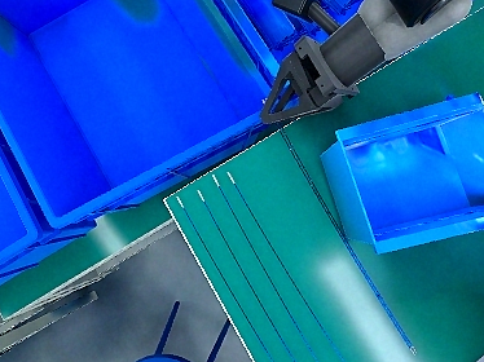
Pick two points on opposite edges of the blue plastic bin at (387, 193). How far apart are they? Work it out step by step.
True size ≈ 13.0 cm
Edges: (400, 113), (440, 238)
Size in the image = √((440 − 400)² + (238 − 113)²) = 131 px
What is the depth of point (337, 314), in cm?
34.8
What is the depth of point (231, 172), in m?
0.375
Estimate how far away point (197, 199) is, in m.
0.377
